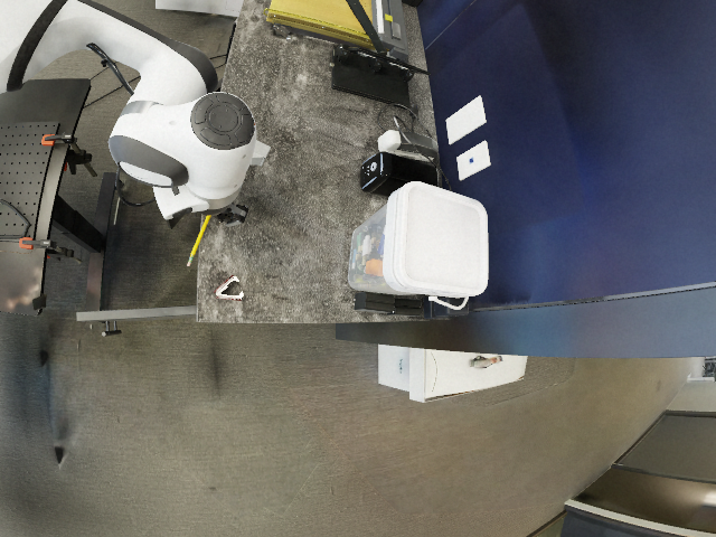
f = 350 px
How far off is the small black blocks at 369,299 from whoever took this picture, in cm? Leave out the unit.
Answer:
72.0
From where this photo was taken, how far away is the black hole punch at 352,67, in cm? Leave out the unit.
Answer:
84.6
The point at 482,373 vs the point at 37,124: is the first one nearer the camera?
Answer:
No.
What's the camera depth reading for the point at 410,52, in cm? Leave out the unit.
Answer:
97.8
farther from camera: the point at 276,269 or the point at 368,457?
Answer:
point at 368,457
